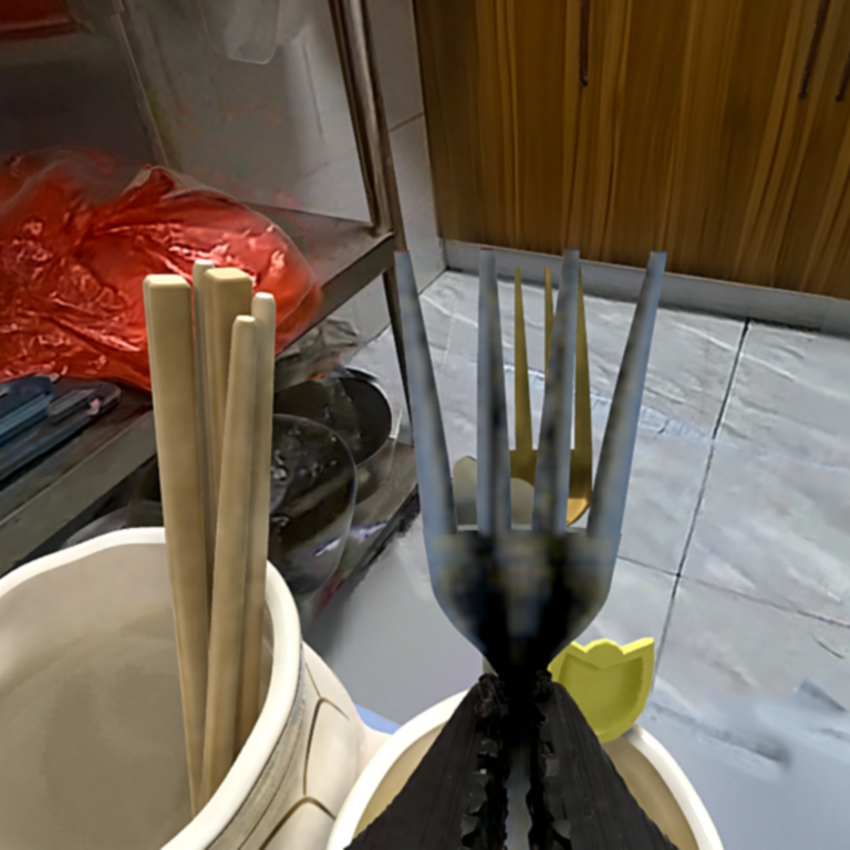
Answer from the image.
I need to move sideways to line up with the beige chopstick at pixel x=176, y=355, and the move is six centimetres to the left.
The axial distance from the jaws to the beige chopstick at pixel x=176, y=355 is three centimetres.
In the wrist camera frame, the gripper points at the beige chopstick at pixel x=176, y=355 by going up.
